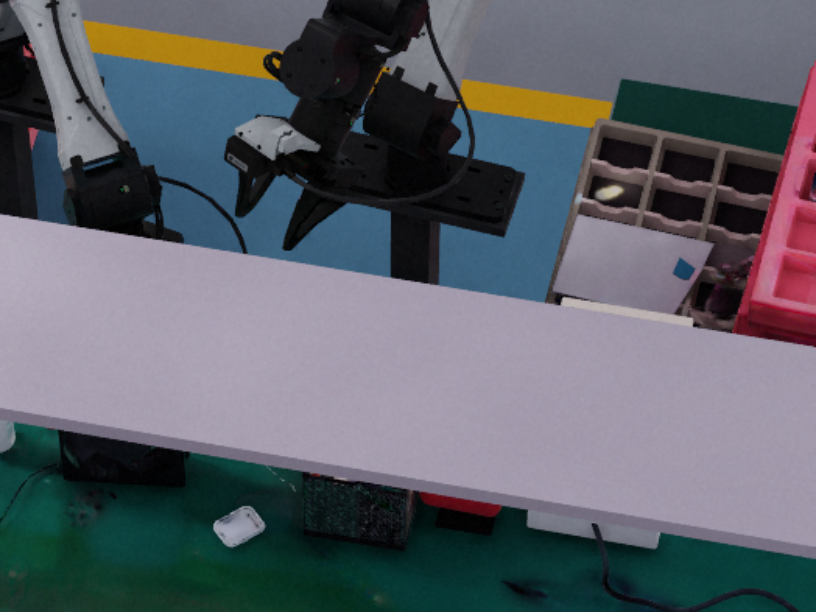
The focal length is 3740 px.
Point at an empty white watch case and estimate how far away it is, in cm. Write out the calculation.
Location: (245, 520)
Endpoints: (219, 537), (258, 516)
Size in the image = sqrt((258 - 219)^2 + (537 - 516)^2) = 44 px
Physical size: about 4.4 cm
Distance = focal length * physical size / size in the image = 3740 * 4.4 / 44 = 374.0 cm
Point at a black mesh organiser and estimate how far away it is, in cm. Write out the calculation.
Location: (349, 505)
Endpoints: (302, 503), (412, 521)
Size in the image = sqrt((412 - 302)^2 + (521 - 503)^2) = 111 px
Physical size: about 10.9 cm
Distance = focal length * physical size / size in the image = 3740 * 10.9 / 111 = 367.3 cm
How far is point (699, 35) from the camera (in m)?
5.001
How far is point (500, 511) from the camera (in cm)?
360.6
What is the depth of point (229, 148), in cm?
351.7
